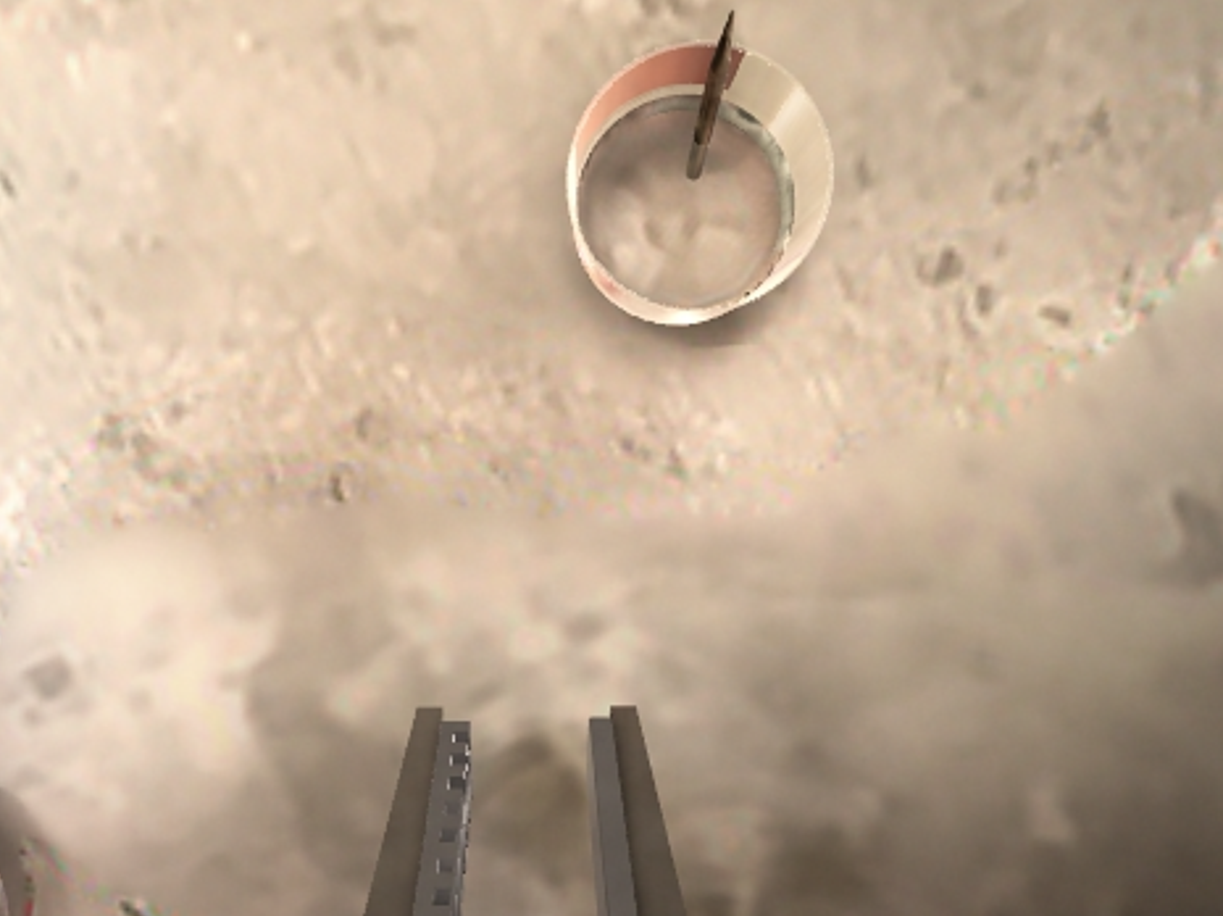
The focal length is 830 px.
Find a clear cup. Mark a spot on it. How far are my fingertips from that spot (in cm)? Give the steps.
Where the fingertips would meet: at (526, 747), depth ≈ 11.4 cm
Clear cup: at (635, 209), depth ≈ 20.9 cm
Forward = object depth - fingertip depth = 20.9 - 11.4 = 9.5 cm
Right of the fingertips ≈ 2.7 cm
Down from the fingertips ≈ -10.7 cm
Straight-line distance = √(forward² + right² + down²) = √(9.5² + 2.7² + (-10.7)²) = 14.6 cm
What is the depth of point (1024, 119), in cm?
23.0
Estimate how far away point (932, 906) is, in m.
0.256
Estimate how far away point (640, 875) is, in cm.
8.7
